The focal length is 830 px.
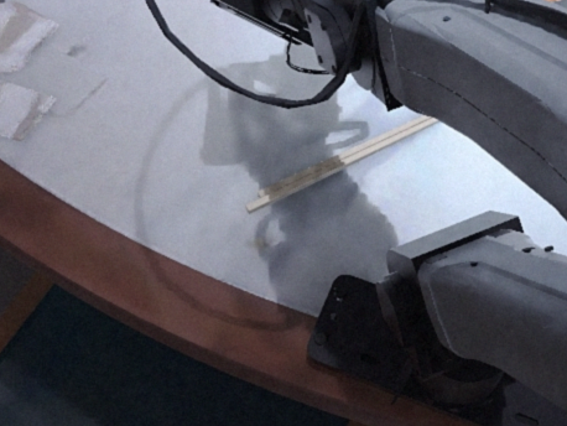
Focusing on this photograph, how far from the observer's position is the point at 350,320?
60.4cm

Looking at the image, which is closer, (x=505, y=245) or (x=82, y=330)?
(x=505, y=245)

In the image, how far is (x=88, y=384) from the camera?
0.896 metres

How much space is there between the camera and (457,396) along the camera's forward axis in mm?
549

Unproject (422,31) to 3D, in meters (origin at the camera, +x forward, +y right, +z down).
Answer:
(0.341, 0.057, -0.075)

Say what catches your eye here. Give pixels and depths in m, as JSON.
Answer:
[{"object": "beige chopstick", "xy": [349, 160], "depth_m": 0.675}]

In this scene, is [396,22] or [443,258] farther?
[443,258]

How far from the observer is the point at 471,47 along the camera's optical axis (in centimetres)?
31.2

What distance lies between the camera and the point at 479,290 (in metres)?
0.397

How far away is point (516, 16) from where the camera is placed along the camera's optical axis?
0.314 m

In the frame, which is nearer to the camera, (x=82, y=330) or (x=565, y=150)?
(x=565, y=150)

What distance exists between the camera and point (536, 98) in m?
0.273

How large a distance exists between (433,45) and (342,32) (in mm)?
69

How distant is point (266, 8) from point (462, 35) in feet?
0.784

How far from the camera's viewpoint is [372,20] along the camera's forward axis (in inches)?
14.69

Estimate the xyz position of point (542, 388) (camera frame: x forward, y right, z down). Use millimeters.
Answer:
(361, 110, 74)

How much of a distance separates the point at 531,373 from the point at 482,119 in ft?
0.389

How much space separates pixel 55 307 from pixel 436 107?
0.686 metres
